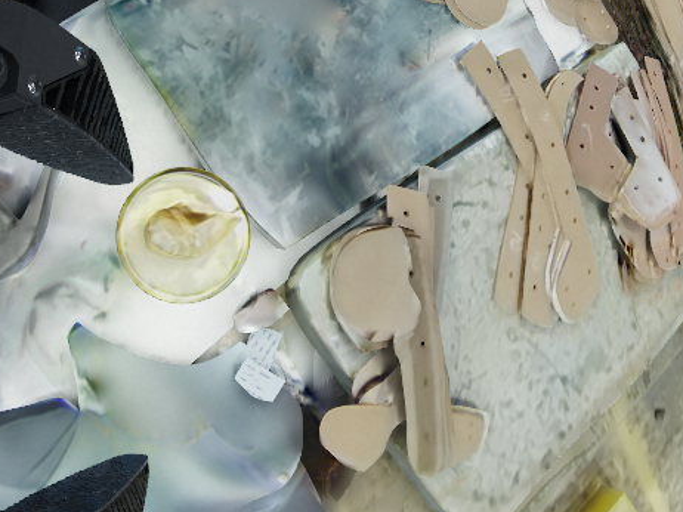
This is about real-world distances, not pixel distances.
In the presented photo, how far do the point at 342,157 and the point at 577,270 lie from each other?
0.241 metres

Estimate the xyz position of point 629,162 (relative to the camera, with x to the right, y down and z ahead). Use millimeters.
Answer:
(276, -94, 485)

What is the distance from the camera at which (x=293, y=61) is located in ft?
1.332

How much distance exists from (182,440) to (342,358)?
5.32 inches

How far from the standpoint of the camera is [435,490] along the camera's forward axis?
1.447 feet

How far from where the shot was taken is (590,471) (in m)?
0.565

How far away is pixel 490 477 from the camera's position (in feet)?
1.512

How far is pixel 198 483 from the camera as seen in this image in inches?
15.09

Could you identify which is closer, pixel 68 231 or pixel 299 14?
pixel 68 231

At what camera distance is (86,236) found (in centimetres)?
38.0

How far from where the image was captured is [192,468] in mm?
385

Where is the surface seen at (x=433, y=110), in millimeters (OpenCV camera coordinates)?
(75, -120, 443)

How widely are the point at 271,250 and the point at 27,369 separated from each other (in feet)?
0.687

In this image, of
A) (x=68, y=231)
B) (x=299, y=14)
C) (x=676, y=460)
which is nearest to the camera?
(x=68, y=231)

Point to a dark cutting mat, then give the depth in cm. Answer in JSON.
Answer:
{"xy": [355, 111], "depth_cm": 42.1}

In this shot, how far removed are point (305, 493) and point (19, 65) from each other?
1.307ft

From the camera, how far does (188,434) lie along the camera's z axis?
389 millimetres

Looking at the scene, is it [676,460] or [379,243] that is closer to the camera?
[379,243]
